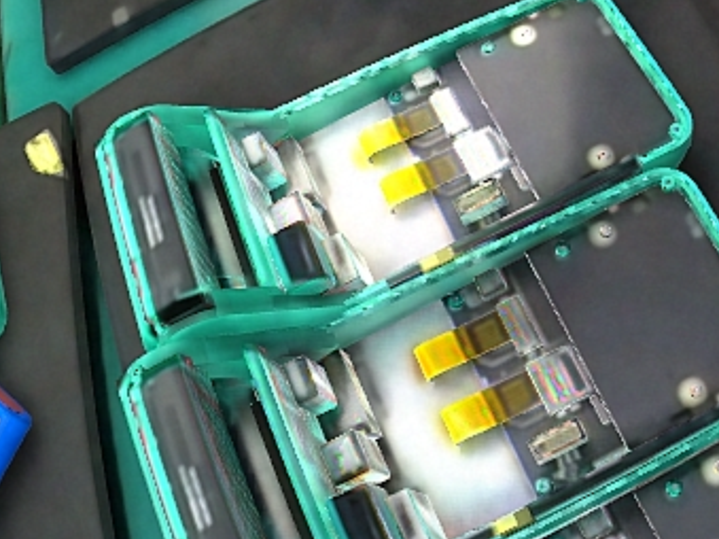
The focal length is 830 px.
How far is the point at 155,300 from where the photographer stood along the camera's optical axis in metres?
0.216

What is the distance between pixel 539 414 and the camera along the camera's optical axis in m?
0.227

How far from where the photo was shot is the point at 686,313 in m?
0.217

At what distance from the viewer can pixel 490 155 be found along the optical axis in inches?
10.10

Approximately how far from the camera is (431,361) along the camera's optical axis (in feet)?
0.779

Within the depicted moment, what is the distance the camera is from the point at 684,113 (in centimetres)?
23.6

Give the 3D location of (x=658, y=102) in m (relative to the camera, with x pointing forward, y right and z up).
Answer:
(0.241, 0.091, 0.052)

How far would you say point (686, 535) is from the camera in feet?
0.649

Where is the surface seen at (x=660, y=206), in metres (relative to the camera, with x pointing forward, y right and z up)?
(0.230, 0.087, 0.019)

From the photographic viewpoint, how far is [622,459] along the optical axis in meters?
0.203

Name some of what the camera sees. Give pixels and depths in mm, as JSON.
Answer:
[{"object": "teal payment terminal", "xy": [461, 145], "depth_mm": 261}]
